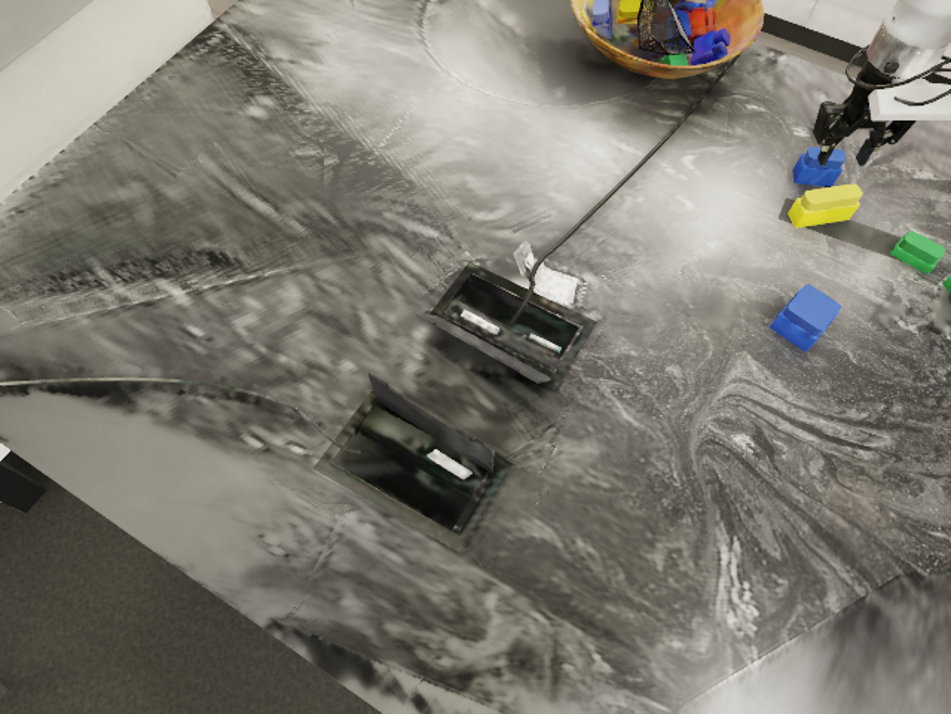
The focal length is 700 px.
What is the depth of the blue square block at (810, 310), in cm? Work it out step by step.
Real span: about 8.2 cm
Edges: (787, 340), (824, 294)
Span in the image = sqrt((824 - 787)^2 + (340 - 294)^2) = 59 px
Distance from the camera = focal length * real span / span in the image = 700 * 8.2 / 59 = 97.3 cm
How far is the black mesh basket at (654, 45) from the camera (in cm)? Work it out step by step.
Real span: about 8.3 cm
Edges: (637, 27), (683, 27)
Span in the image = 683 - 637 = 46 px
Distance from the camera = focal length * real span / span in the image = 700 * 8.3 / 46 = 126.3 cm
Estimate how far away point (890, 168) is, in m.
1.188
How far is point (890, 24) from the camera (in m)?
0.901
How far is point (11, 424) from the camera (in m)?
0.955
